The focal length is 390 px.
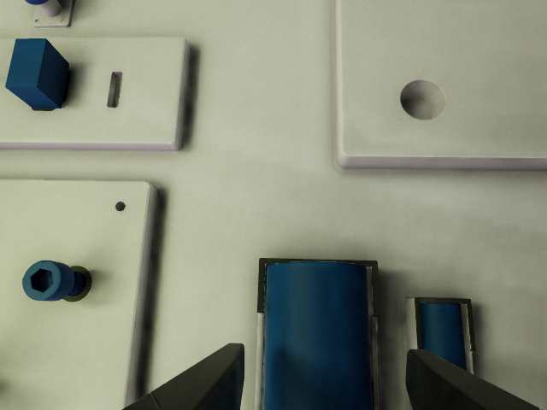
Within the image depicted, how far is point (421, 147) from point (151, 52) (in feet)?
0.38

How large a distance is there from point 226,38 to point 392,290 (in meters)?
0.13

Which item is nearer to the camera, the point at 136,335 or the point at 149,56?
the point at 136,335

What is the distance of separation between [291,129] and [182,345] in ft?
0.31

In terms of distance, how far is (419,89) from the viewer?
0.15 m

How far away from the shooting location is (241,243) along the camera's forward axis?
14.9 centimetres

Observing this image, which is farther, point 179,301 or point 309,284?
point 179,301

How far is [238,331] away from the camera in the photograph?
0.14 meters

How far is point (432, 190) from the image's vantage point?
15.2 cm

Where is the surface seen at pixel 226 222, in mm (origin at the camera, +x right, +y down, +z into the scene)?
(-19, 7, 152)

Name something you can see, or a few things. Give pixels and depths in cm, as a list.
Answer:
- large blue cylinder (324, 319): 10.9 cm

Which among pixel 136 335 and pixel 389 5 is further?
pixel 389 5

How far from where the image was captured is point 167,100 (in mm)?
157

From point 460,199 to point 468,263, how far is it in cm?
2.5

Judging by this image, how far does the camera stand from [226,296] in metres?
0.14

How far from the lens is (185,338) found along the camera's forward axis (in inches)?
5.56

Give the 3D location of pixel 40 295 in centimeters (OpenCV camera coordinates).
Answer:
(-7.2, 2.8, 12.0)

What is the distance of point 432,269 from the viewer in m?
0.14
